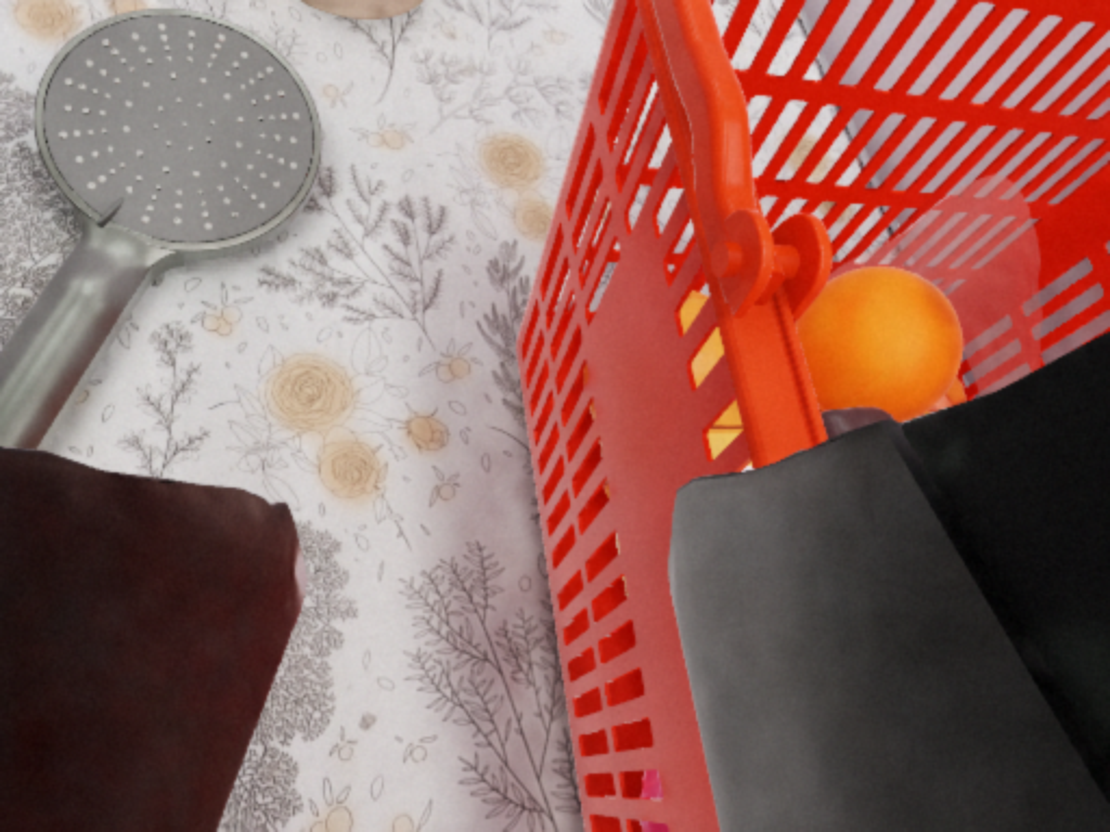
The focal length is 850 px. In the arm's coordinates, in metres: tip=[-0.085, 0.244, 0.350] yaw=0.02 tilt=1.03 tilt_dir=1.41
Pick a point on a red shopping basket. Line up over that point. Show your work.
Red shopping basket: pixel (612, 690)
Going straight down, the gripper lands at: (324, 723)
Error right in the image ≈ 0.117 m
Error up in the image ≈ 0.016 m
Image right, in the arm's axes = (cos(yaw), sin(yaw)) = (cos(0.02), sin(0.02)) = (1.000, 0.020)
Image up, in the arm's axes = (-sin(yaw), cos(yaw)) = (-0.020, 1.000)
Move = error right × image right + error up × image up = 0.117 × (1.000, 0.020) + 0.016 × (-0.020, 1.000) = (0.117, 0.018) m
Goal = tip + move = (-0.085, 0.244) + (0.117, 0.018) = (0.032, 0.262) m
Length of the move = √(0.117² + 0.018²) = 0.118 m
Lined up already (within 0.02 m)? 0.118 ≥ 0.02, so no
